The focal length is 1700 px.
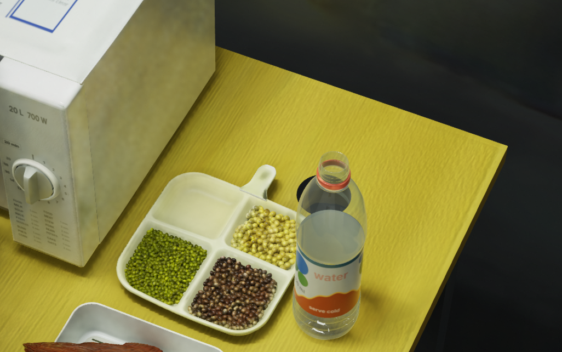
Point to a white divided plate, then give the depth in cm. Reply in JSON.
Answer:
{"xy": [195, 200], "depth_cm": 172.3}

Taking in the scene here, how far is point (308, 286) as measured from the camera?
1560 mm

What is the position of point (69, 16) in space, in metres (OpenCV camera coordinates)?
(-0.190, -0.143, 1.531)

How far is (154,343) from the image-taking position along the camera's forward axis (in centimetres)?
158.8

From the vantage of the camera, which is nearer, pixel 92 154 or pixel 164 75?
pixel 92 154

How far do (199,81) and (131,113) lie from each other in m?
0.174

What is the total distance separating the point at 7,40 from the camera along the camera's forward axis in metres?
1.512

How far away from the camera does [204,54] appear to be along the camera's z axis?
176.7 centimetres

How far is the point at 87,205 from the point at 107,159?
4.8 centimetres

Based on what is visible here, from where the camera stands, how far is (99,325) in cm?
160.4

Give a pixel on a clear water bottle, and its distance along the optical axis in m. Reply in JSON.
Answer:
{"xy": [319, 296], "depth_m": 1.562}

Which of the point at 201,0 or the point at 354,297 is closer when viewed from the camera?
the point at 354,297

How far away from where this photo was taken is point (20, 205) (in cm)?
161.1

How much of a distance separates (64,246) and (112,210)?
0.064 m

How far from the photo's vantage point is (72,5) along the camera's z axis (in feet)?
5.054

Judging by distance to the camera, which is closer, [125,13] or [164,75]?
[125,13]

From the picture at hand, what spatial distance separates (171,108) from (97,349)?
0.296m

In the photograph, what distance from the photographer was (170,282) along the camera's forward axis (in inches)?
64.94

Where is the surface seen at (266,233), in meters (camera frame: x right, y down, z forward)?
(-0.014, 0.057, 1.683)
